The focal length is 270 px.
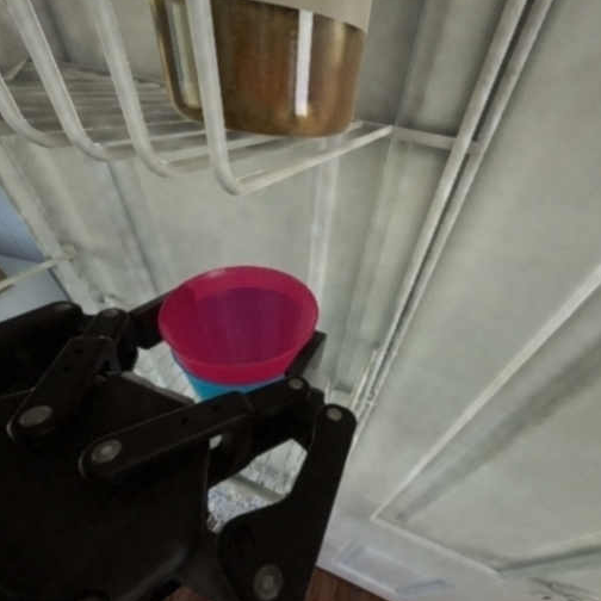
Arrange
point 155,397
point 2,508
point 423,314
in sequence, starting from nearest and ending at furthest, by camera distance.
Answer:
point 2,508, point 155,397, point 423,314

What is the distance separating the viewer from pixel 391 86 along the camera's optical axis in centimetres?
13.1

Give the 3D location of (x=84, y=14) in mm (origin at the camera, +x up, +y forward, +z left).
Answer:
(145, 173, 110)

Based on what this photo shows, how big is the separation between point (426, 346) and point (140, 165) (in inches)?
9.12

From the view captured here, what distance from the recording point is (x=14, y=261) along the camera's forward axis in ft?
2.90

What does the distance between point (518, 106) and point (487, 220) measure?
43 millimetres

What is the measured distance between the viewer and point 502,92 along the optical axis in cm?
10.4

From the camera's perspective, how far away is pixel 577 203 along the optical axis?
4.46 inches

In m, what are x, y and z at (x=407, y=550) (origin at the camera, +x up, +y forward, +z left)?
(-0.463, 0.437, -0.199)

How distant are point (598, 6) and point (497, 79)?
1.10 inches

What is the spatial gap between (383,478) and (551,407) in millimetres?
223

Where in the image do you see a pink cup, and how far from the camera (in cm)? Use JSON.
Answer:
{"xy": [239, 336], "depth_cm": 19.8}

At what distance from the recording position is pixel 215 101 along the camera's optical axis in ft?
0.12

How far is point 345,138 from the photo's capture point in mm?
149

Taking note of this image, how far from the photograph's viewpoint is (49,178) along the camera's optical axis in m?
0.25

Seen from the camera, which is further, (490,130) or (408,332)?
(408,332)

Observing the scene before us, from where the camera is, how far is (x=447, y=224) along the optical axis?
0.439ft

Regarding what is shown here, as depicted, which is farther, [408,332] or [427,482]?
[427,482]
